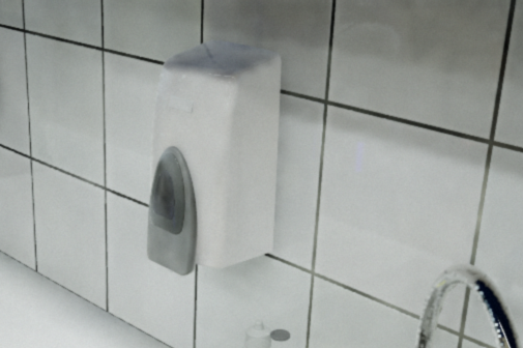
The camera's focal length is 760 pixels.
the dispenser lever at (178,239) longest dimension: 5.7 inches
